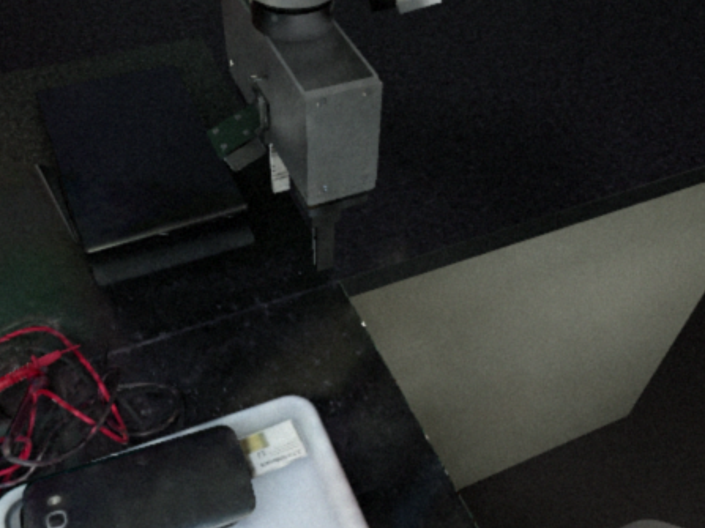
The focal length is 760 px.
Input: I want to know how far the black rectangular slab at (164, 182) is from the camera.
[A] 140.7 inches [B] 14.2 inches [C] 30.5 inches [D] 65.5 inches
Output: C
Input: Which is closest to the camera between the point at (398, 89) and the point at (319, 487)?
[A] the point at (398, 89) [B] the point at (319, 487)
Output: B
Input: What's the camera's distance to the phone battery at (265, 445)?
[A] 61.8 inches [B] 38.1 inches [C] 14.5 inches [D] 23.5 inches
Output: D
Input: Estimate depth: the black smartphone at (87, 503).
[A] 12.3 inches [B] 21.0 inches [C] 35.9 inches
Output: B
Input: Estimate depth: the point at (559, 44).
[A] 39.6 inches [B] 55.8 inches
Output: A
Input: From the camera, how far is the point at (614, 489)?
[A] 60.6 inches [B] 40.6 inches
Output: A
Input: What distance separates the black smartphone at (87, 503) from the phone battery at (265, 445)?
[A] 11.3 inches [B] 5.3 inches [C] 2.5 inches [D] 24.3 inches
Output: B
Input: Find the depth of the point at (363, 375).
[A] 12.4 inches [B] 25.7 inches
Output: B
